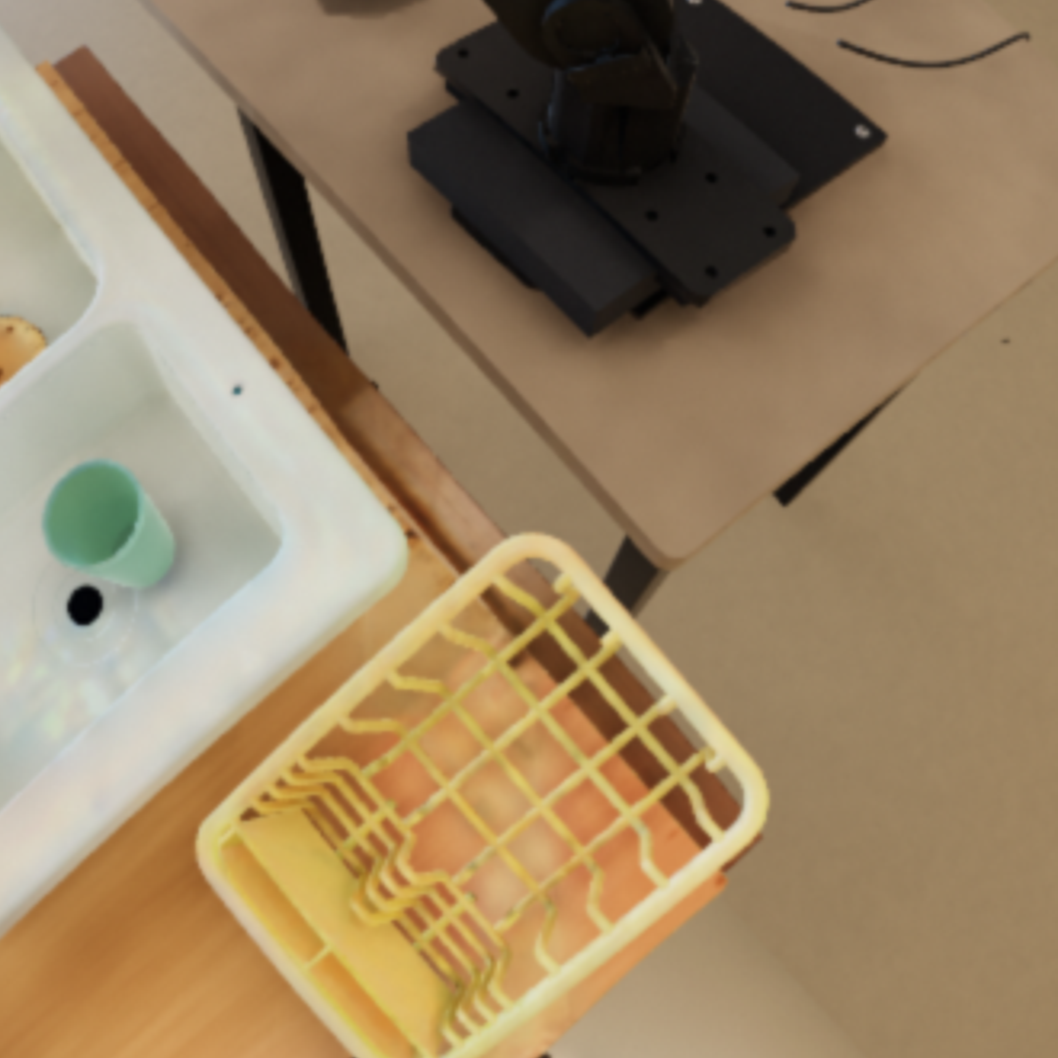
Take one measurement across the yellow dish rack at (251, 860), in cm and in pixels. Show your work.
True size ≈ 13.0 cm
Edges: (356, 676), (600, 964)
Apparent size = √((600 − 356)² + (964 − 676)²) = 377 px
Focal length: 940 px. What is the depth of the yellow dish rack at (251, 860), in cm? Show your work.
Depth = focal length × true size ÷ apparent size = 940 × 13.0 ÷ 377 = 32.4 cm
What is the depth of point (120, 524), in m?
0.330
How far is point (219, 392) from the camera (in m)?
0.299
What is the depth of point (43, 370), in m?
0.288
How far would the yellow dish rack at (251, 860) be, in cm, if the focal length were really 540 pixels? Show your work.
Depth = focal length × true size ÷ apparent size = 540 × 13.0 ÷ 377 = 18.6 cm
